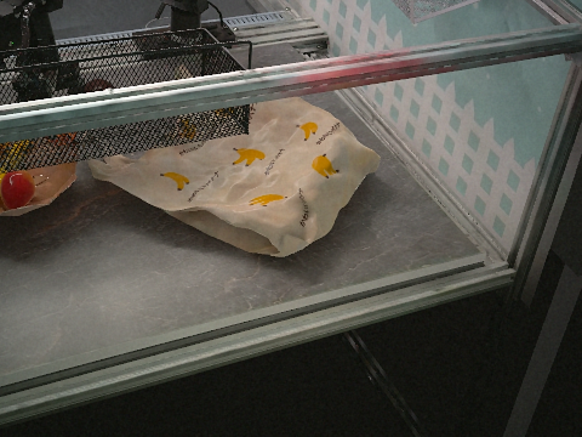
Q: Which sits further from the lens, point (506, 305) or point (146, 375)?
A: point (506, 305)
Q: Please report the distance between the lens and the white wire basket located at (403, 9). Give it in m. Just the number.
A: 1.72
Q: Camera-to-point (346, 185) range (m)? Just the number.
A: 1.77
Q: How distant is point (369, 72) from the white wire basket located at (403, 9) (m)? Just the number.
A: 0.40
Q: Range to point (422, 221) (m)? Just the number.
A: 1.81
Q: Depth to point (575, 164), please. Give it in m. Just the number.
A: 1.64
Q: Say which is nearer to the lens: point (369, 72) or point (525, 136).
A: point (369, 72)
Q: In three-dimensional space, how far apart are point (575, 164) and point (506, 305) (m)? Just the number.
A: 0.31
